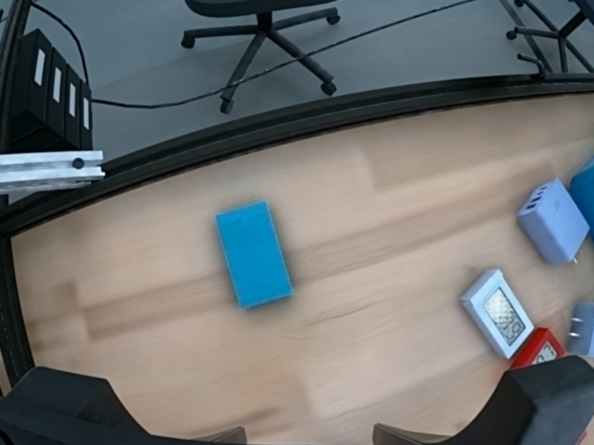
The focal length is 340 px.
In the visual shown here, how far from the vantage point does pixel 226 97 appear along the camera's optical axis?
1056 millimetres

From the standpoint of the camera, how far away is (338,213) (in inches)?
9.08

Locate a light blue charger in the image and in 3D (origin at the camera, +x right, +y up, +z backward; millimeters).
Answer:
[565,238], at (208, -11, -206)

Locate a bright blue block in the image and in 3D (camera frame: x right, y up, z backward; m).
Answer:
(255,262), at (-0.025, -0.025, -0.206)

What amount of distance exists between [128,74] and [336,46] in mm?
838

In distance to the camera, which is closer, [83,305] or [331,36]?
[83,305]

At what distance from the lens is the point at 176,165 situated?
21.4cm

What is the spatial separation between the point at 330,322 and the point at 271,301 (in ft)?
0.137

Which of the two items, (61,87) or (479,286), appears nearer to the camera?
(479,286)

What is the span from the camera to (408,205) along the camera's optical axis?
23.4cm

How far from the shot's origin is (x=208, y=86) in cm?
116.7

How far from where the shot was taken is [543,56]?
1.304 meters

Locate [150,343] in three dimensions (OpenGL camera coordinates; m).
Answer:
(-0.101, -0.082, -0.208)

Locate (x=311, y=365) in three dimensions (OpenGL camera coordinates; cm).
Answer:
(0.9, -9.4, -21.1)

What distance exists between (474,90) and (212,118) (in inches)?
41.08

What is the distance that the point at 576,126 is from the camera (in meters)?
0.261

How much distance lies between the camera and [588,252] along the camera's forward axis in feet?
0.775

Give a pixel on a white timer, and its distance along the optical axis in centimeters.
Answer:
(486, 307), 21.0 centimeters

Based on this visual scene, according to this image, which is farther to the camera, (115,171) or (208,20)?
(208,20)

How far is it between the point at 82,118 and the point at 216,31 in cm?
92.2
